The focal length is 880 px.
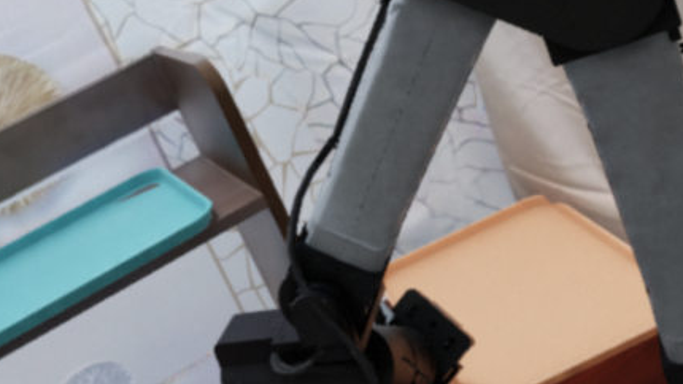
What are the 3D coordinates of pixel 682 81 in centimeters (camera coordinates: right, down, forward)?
(16.9, -5.5, 44.3)

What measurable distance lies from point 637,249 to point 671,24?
0.132 m

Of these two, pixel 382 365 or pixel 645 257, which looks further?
pixel 382 365

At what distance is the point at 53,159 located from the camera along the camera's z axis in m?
0.839

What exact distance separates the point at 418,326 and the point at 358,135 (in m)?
0.230

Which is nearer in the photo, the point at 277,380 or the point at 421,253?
the point at 277,380

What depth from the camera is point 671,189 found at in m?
0.470

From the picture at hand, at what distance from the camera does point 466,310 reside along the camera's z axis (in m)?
0.844

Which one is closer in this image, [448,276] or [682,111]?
[682,111]

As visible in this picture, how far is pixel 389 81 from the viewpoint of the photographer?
0.482 meters

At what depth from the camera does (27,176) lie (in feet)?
2.731

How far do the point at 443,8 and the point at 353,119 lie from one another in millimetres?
87

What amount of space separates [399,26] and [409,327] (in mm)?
294

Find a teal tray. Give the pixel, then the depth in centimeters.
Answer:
(81, 265), 74.9 centimeters

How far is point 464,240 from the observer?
96.4 cm

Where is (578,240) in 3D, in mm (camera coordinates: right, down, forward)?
(235, 48, 881)

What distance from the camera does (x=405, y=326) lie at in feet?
2.249

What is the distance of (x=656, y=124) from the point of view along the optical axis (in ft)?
1.492
